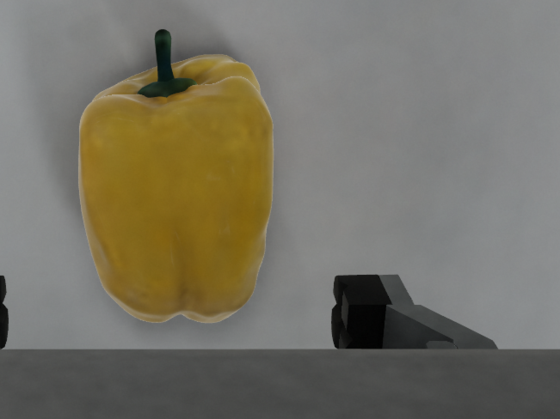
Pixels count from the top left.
[request] How long is the yellow bell pepper at 193,156 at its longest point? Report lengths in millimeters. Leave out the unit.
[reply] 92
[request] To grasp the yellow bell pepper at 193,156, what opening width is needed? Report lengths in millimeters. Leave out the unit.
[reply] 62
[request] How far is the yellow bell pepper at 193,156 from me, looking through this camera? Report lengths in millimeters. Leave out the unit.
[reply] 271
